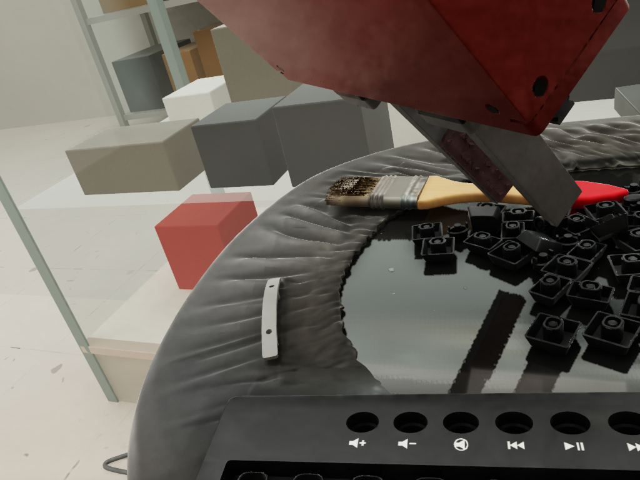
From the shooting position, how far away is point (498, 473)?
0.16 meters

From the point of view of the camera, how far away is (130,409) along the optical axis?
91.7 cm

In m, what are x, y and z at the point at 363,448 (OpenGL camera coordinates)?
(0.014, -0.067, -0.178)

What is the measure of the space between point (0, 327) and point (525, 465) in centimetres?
135.4

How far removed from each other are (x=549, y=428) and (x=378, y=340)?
0.323 ft

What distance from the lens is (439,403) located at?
0.609 feet

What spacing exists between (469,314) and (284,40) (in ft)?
0.48

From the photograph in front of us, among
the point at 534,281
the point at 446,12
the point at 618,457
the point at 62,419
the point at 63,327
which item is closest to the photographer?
the point at 446,12

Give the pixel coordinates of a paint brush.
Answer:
(357, 190)

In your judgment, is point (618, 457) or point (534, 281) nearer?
point (618, 457)

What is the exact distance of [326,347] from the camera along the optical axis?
0.847 ft

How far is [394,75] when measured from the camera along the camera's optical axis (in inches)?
6.72

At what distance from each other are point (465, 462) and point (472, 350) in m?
0.08

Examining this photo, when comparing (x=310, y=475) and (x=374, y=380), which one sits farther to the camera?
(x=374, y=380)

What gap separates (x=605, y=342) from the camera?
8.50 inches

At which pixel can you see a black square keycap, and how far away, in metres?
(481, 244), 0.296 metres

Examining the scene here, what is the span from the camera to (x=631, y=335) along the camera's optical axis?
0.22 m

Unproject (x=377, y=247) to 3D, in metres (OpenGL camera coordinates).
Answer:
(0.035, -0.004, -0.331)

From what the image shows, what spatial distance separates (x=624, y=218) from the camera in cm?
26.8
